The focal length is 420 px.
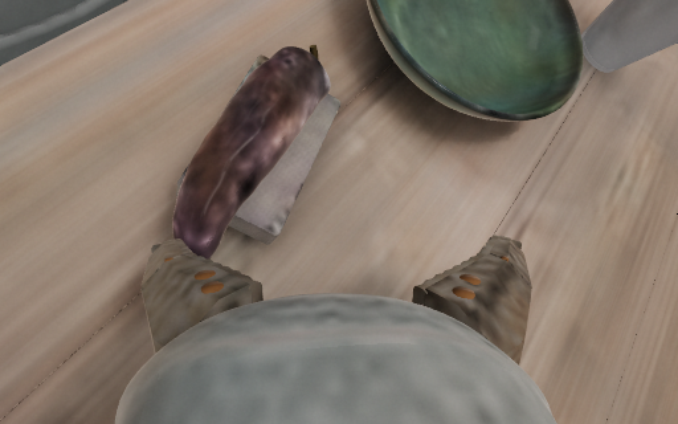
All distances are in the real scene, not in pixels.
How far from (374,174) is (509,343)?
196 millimetres

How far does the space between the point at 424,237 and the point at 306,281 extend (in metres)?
0.10

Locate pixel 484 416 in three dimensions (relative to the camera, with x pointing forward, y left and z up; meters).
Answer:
(0.066, -0.023, -0.032)

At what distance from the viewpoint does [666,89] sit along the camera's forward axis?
0.49 metres

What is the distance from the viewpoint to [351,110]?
317 millimetres

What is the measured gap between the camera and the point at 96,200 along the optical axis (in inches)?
9.25

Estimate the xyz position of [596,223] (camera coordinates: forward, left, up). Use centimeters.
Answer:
(37.5, -22.8, -1.0)

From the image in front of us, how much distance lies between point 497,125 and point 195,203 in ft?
0.90

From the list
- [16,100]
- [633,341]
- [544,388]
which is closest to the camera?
[16,100]

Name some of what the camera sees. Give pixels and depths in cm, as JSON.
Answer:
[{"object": "reddish-brown curved cylinder", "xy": [245, 151], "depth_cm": 21.5}]

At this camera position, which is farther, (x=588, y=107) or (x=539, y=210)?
(x=588, y=107)

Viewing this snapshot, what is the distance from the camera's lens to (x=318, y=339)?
7.8cm

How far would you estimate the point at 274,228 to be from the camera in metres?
0.24

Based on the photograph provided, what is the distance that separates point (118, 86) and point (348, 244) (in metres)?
0.17

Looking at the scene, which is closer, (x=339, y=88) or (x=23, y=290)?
(x=23, y=290)

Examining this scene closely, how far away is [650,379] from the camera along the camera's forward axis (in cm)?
34.2

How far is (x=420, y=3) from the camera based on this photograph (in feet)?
1.21

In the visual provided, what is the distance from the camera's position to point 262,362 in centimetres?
7.3
